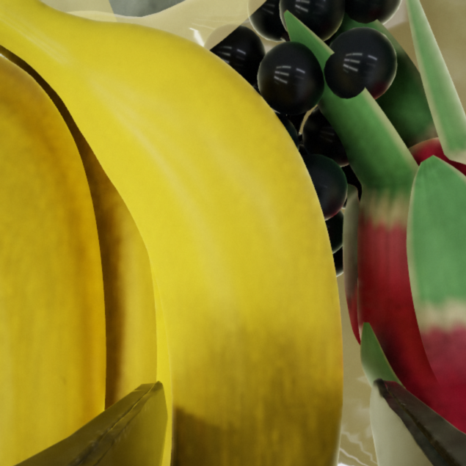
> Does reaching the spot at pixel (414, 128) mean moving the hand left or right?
right
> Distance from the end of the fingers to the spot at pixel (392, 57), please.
0.085 metres
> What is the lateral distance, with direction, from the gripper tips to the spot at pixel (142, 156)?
left by 0.021 metres
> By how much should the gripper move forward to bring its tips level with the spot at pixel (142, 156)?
0.009 metres
